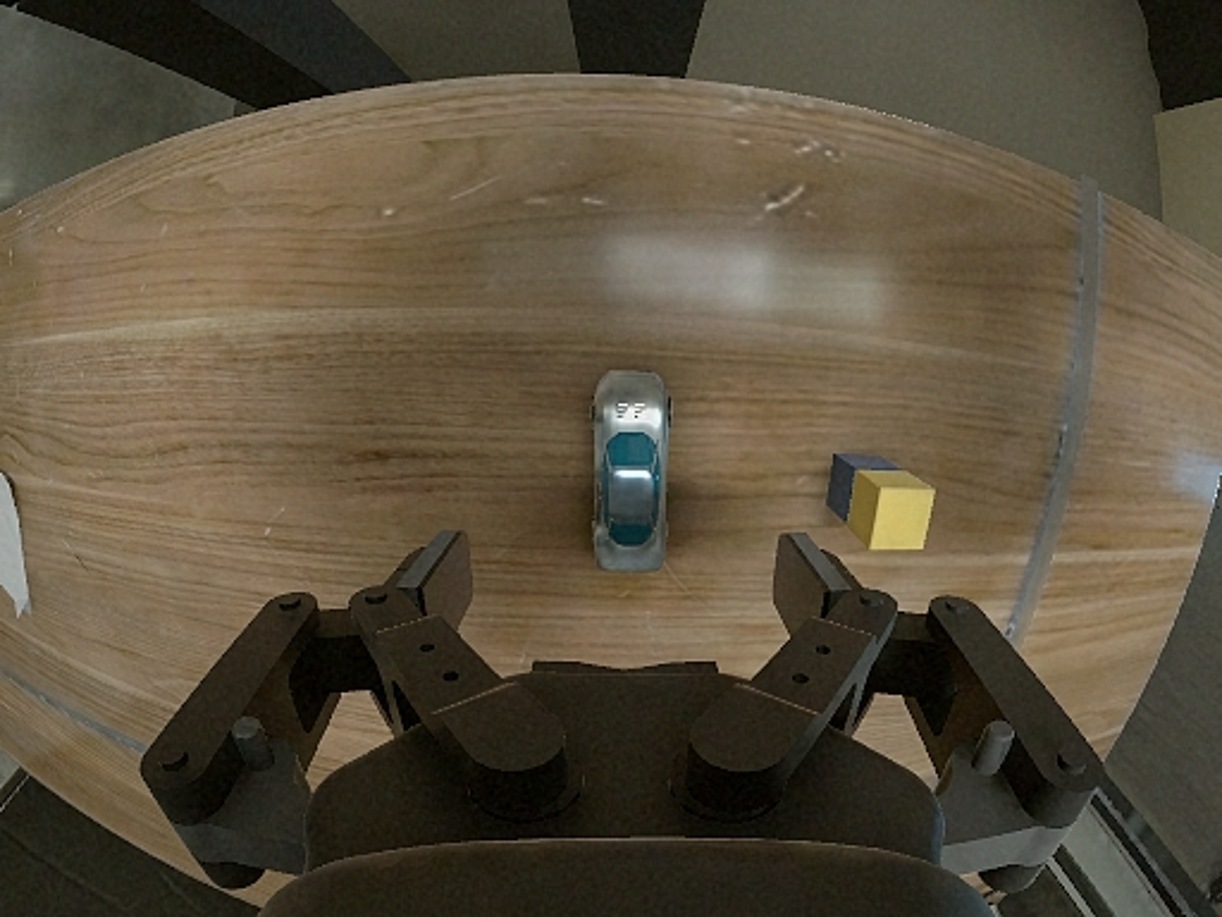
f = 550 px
Q: Roughly how long would you say the grey toy car at (631, 409) is?
A: 87 millimeters.
Q: Which is at a greater distance from the camera, the blue block at (841, 495) or the yellow block at (886, 497)?
A: The blue block.
Q: How wide should I open the fingers to get around the grey toy car at (631, 409)?
A: 30 millimeters.
Q: How far away does the grey toy car at (631, 409) sit from the point where this was shot?
A: 223 millimeters.
